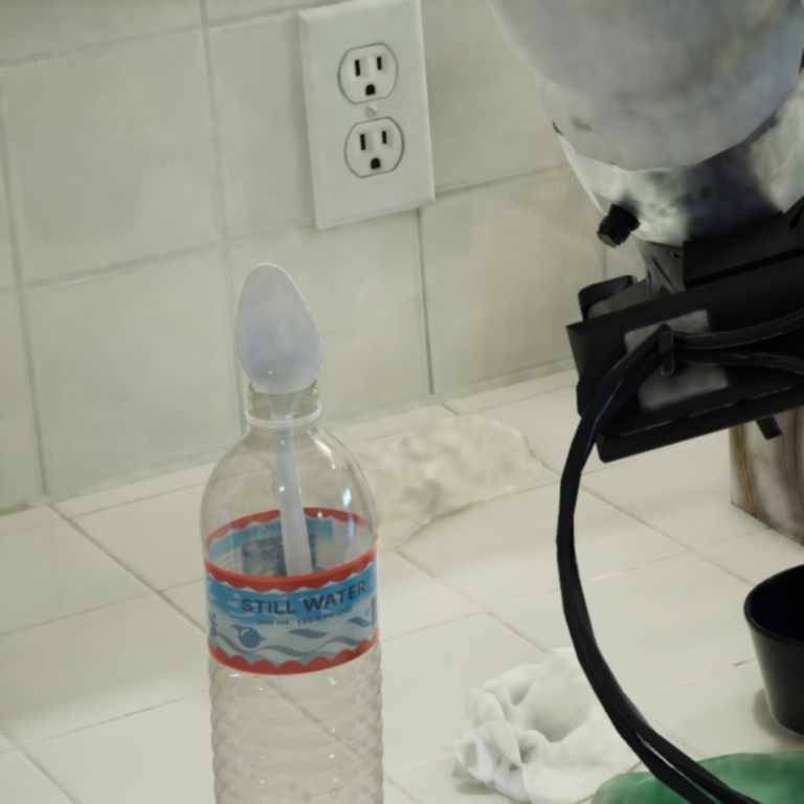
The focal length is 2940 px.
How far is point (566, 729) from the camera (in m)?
1.168
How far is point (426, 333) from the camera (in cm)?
154.9
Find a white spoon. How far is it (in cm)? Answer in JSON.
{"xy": [285, 320], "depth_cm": 102.7}
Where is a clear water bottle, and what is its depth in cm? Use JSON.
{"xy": [289, 717], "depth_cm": 104.9}
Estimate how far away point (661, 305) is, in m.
0.932
